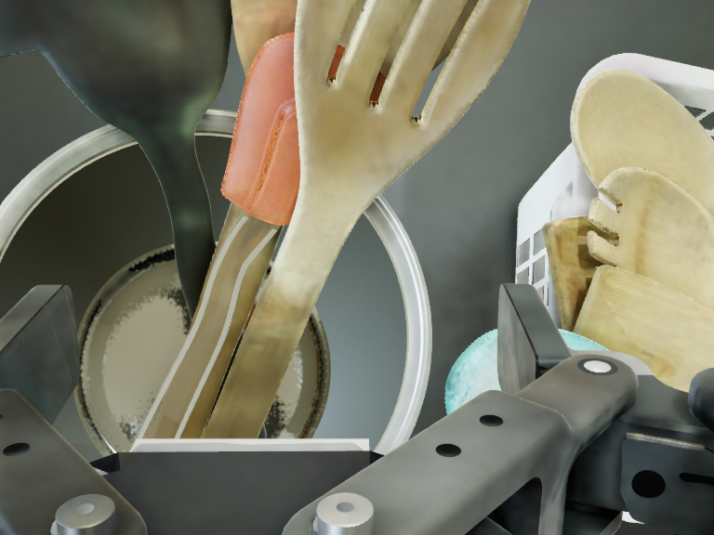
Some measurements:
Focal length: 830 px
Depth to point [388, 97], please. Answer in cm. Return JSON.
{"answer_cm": 24.2}
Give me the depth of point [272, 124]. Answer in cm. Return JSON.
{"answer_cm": 26.0}
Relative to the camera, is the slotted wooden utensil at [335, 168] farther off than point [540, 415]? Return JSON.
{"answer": true}
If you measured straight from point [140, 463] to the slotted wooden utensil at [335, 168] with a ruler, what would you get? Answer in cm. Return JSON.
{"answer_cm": 16.6}
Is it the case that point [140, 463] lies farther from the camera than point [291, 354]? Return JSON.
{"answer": false}
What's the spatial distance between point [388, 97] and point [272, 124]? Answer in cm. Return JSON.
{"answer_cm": 4.0}
